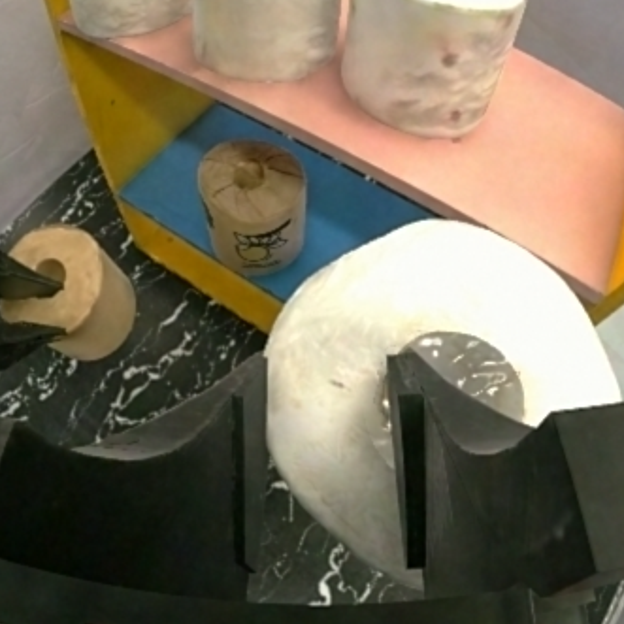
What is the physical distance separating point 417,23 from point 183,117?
1.529ft

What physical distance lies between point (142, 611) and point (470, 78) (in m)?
0.29

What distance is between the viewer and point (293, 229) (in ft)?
1.61

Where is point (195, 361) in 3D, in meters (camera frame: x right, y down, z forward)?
(-0.158, 0.067, 0.652)

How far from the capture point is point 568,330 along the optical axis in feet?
0.44

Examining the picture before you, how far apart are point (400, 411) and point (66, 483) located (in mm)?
73

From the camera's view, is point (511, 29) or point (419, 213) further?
point (419, 213)

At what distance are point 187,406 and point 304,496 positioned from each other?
0.160 feet

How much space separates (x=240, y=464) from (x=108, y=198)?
748mm

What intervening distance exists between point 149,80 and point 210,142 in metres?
0.13

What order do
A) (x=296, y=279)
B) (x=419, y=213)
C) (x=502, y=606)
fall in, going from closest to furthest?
(x=502, y=606), (x=296, y=279), (x=419, y=213)

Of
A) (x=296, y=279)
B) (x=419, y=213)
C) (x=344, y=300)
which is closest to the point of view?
(x=344, y=300)

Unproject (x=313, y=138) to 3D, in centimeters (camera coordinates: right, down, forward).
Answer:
(0.0, -10.9, 29.8)

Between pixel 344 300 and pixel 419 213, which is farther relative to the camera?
pixel 419 213

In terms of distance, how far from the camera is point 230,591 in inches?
3.96

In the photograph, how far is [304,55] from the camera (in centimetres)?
29.9

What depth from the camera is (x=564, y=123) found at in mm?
318

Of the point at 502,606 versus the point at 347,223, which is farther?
the point at 347,223

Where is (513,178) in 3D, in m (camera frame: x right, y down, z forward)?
(0.130, -0.085, 0.290)

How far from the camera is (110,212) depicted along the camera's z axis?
2.424 feet

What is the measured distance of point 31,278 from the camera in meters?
0.37

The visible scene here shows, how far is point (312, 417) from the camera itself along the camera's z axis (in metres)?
0.13

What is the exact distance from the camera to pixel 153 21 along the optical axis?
1.066 ft
